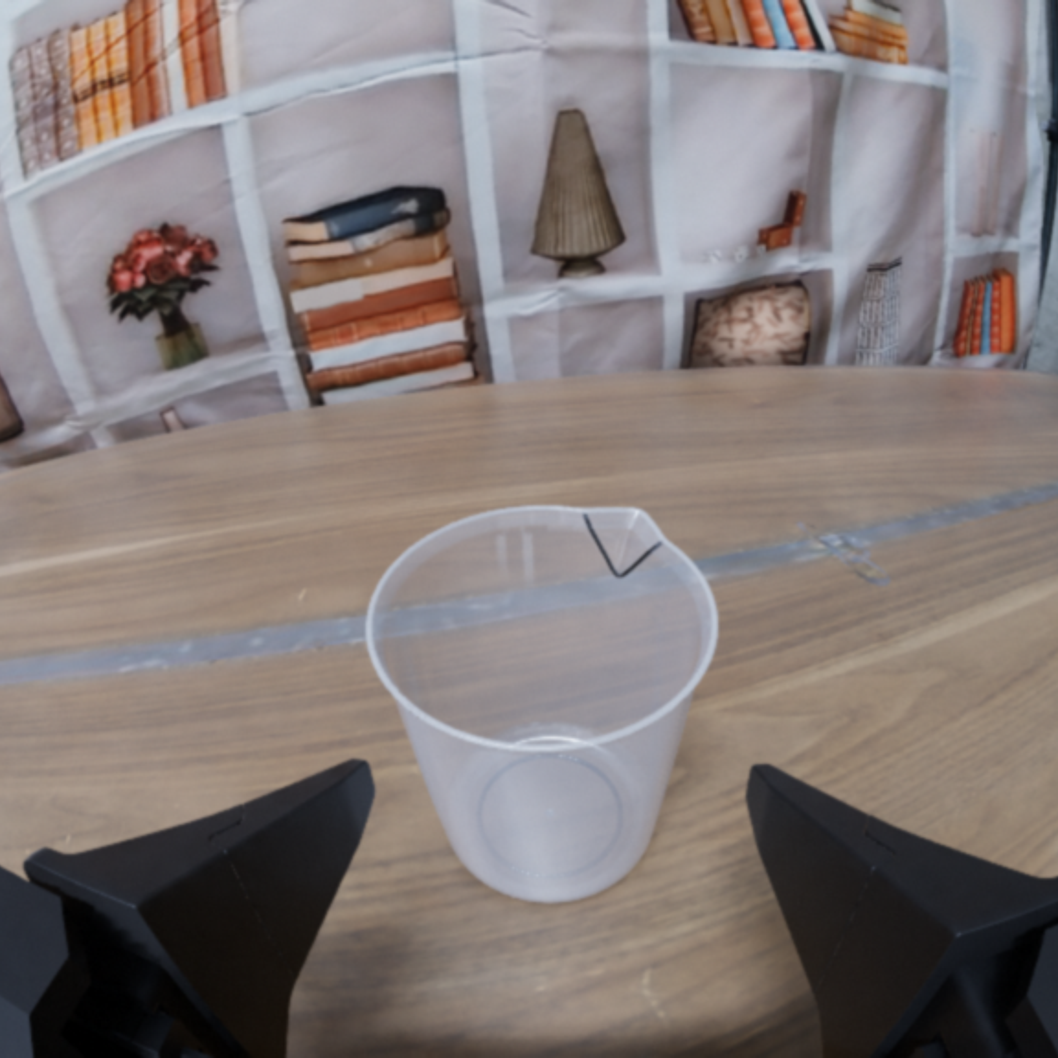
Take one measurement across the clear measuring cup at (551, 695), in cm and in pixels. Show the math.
Physical size ≈ 6.9 cm
Edge pixels: (415, 755), (718, 624)
Size in the image = √((718 − 415)² + (755 − 624)²) = 330 px
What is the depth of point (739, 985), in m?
0.132
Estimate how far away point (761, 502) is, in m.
0.342
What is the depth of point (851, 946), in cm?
7.2
